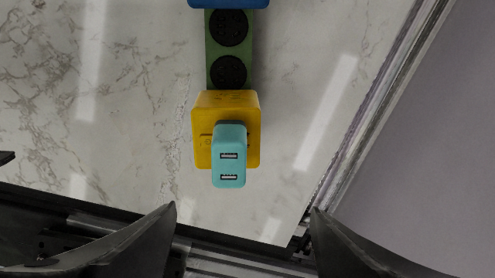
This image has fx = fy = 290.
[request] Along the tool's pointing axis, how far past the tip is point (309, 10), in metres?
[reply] 0.225 m
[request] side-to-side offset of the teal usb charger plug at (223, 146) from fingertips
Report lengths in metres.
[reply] 0.016 m to the left
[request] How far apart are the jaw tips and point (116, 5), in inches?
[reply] 10.0 in
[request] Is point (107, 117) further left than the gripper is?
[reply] yes
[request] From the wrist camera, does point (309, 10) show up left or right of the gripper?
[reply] right
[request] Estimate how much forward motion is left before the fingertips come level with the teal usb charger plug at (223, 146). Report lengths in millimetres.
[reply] 63 mm
